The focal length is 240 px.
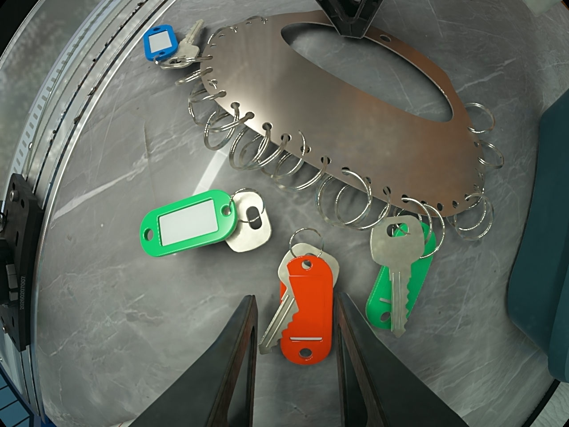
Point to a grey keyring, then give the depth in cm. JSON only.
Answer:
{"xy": [310, 93], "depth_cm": 10.1}

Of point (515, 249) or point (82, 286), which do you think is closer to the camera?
point (515, 249)

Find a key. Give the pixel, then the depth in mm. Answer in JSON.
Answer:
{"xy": [311, 329], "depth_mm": 93}

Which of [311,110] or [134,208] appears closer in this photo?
[311,110]

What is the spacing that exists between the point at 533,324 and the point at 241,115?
189 millimetres

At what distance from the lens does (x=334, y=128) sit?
9.8 centimetres

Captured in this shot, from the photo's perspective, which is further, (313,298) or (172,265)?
(172,265)

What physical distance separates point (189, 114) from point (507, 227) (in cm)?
21.3

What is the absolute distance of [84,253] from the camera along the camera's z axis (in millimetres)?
130

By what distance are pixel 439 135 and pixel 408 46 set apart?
0.068 meters

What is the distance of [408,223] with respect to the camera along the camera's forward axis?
90 millimetres

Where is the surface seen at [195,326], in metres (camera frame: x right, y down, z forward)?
(-0.051, 0.065, 0.122)

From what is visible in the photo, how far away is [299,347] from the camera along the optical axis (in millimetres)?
92

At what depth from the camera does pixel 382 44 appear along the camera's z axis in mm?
113

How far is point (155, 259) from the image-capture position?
125mm

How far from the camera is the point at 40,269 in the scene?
0.139 meters

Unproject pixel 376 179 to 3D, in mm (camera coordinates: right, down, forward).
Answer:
(38, -14, 94)

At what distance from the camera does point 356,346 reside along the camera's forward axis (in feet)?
0.211

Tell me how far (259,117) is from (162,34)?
0.112m
